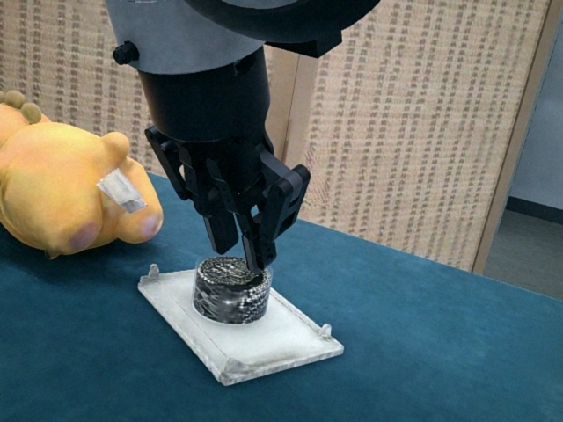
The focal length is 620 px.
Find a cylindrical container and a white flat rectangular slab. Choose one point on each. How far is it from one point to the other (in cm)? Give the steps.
Cylindrical container: pixel (215, 296), depth ~ 44.4 cm
White flat rectangular slab: pixel (220, 352), depth ~ 41.9 cm
Gap across the image ~ 3.4 cm
Depth gap = 44.4 - 41.9 = 2.5 cm
Straight-line distance = sqrt(gap across the image**2 + depth gap**2) = sqrt(3.4**2 + 2.5**2) = 4.2 cm
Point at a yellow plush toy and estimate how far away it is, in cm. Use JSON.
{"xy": [57, 163], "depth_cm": 46.4}
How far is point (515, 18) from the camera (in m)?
0.996
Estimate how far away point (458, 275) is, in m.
0.620
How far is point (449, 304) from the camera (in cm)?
55.6
